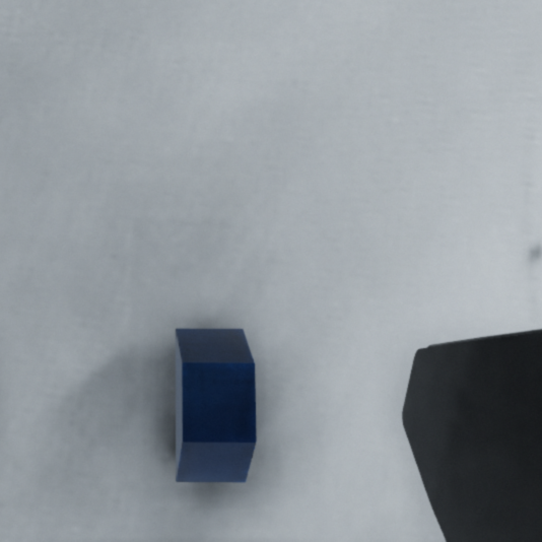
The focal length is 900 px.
Compared with the jaws, the spot at pixel 342,435 is off to the right.
Relative to the jaws, the side-to-side position of the spot at pixel 353,458 is 0.025 meters to the right.
The scene depth at the spot at pixel 342,435 is 0.136 meters.
